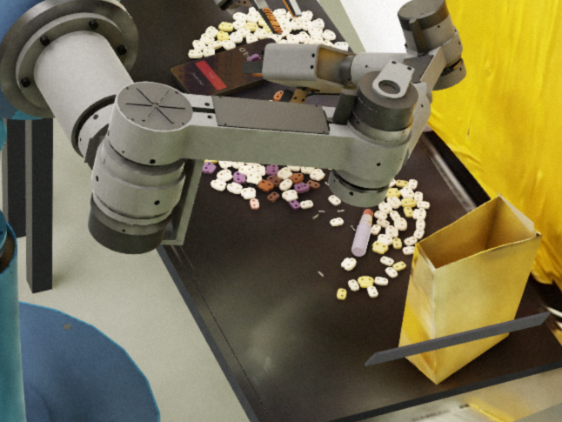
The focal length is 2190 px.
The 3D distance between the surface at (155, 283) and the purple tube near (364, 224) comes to 101 centimetres.
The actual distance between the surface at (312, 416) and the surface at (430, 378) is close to 16 centimetres.
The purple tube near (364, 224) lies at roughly 276 centimetres from the camera.
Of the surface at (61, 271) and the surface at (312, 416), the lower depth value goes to the surface at (312, 416).
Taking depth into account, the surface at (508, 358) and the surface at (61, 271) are 126 centimetres apart.
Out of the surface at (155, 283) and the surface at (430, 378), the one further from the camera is the surface at (155, 283).
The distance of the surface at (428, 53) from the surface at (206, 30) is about 53 centimetres.
